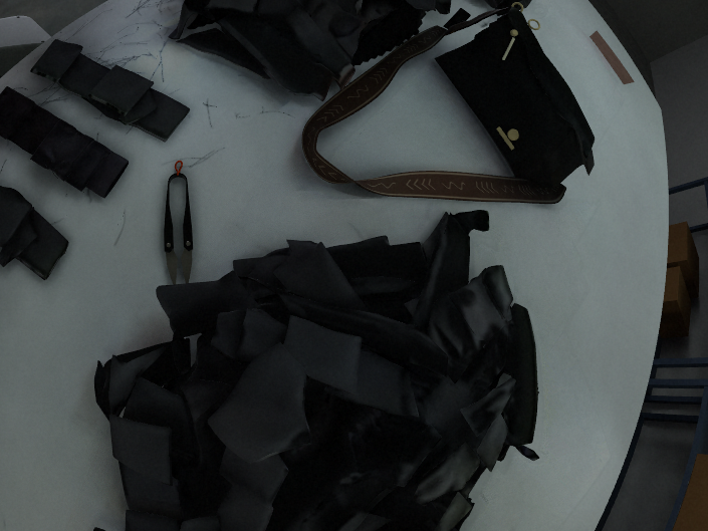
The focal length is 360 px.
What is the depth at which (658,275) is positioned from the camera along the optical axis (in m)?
0.763

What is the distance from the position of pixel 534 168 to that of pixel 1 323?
666mm

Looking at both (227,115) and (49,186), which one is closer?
(49,186)

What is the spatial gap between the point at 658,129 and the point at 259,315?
5.832 feet

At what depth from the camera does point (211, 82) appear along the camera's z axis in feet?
1.090

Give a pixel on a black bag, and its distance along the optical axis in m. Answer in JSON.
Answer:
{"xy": [517, 114], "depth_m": 0.437}

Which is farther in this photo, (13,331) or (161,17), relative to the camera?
(161,17)

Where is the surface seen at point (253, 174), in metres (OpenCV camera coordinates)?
(-0.098, -0.090, 0.336)

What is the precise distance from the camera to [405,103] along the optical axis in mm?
437

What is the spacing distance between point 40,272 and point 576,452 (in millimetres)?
781

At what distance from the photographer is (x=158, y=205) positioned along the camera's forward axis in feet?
0.959

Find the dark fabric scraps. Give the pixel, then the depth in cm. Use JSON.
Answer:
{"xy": [302, 271], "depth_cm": 28.7}

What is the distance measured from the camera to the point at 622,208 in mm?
694

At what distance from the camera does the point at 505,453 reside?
1.315 ft

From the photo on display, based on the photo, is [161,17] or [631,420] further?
[631,420]

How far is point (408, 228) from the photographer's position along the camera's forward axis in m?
0.401

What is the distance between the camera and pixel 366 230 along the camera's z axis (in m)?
0.377

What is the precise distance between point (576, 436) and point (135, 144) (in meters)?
0.752

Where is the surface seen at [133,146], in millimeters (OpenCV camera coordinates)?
(-212, -118, 289)
